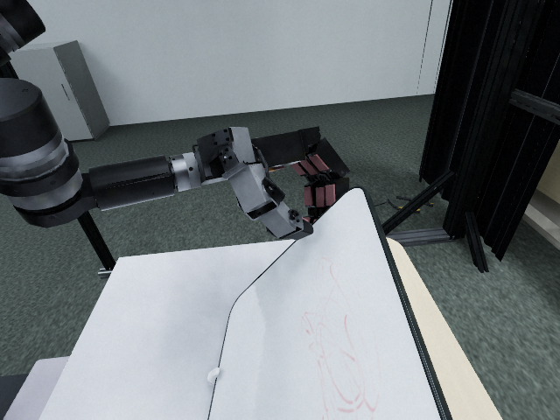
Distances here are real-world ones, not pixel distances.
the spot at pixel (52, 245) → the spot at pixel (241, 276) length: 1750 millimeters.
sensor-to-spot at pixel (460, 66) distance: 1600 millimeters.
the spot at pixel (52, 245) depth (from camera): 1831 millimeters.
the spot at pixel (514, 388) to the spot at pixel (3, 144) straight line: 1401 millimeters.
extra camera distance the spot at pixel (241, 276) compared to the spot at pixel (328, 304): 296 millimeters.
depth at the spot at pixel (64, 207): 330 millimeters.
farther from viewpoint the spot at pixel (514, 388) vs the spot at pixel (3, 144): The spot at pixel (514, 388).
